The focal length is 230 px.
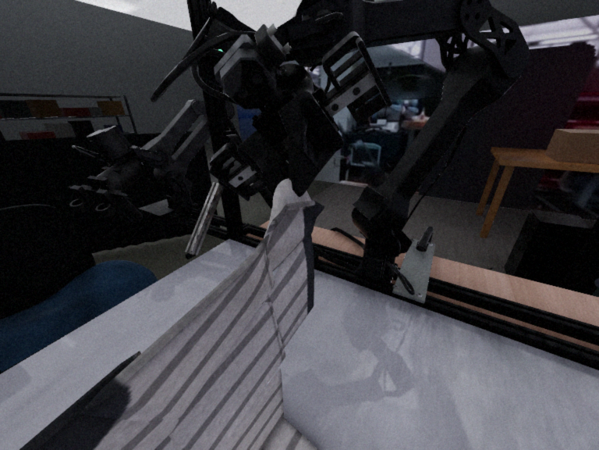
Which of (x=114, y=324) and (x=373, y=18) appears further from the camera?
(x=114, y=324)

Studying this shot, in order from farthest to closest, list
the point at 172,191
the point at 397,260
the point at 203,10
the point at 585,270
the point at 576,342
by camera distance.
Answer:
the point at 585,270
the point at 172,191
the point at 397,260
the point at 203,10
the point at 576,342

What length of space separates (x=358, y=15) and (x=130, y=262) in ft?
3.276

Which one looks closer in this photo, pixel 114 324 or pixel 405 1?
pixel 405 1

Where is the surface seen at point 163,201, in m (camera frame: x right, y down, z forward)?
(-0.465, -0.079, 0.799)

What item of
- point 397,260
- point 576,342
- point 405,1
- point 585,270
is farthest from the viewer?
point 585,270

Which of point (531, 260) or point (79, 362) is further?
point (531, 260)

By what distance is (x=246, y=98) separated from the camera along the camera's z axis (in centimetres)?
20.8

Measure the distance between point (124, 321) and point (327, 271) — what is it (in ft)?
1.180

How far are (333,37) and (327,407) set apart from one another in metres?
0.399

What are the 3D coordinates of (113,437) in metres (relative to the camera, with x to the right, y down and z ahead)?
(-0.069, 0.079, 0.087)

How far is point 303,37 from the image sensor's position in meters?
0.236

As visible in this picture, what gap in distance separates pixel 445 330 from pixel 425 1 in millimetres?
425

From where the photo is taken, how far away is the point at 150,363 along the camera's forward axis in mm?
82

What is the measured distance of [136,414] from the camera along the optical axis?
8.8 centimetres

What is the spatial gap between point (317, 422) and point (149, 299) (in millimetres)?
342

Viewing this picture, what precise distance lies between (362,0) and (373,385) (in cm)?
43.4

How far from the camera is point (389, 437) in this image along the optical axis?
240 mm

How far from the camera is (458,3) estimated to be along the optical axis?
0.884ft

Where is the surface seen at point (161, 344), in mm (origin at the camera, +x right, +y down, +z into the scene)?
(-50, 43, 84)

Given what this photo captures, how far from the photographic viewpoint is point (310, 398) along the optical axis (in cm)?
27.3

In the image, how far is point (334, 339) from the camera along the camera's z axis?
34.1cm

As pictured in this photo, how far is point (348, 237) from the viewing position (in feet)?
1.998
